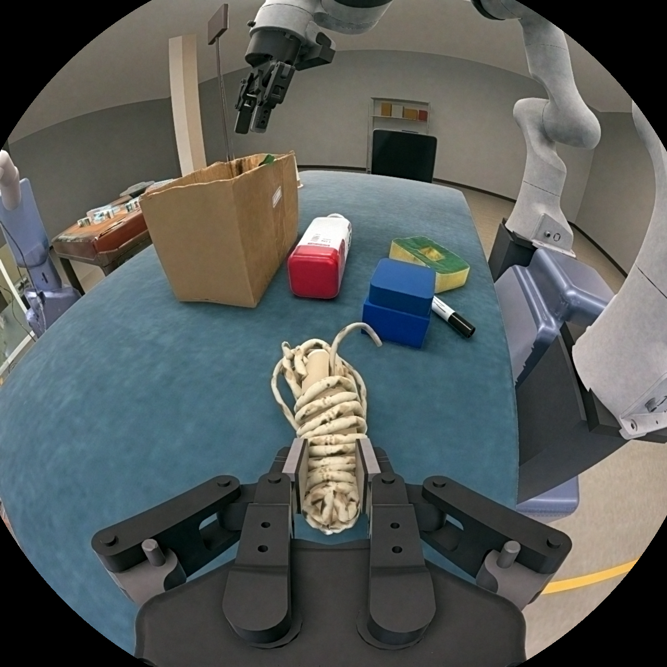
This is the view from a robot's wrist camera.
I'm wondering how far the point at <347, 260> is from the point at <122, 421>. Use millimeters. 361 millimeters.
Measure the cardboard box at <247, 226> to the blue block at <395, 299>, straight line. Use millimeters. 170 millimeters.
How far away does the cardboard box at <247, 226> sit from the point where this was shot? Use millimeters. 250 millimeters.
Ranking the blue block at <395, 299> and the point at <452, 200> by distance from the camera, which comes out farther? The point at <452, 200>.
From where this photo was taken, how far away is the point at <40, 365>? Use millimeters. 221 millimeters.
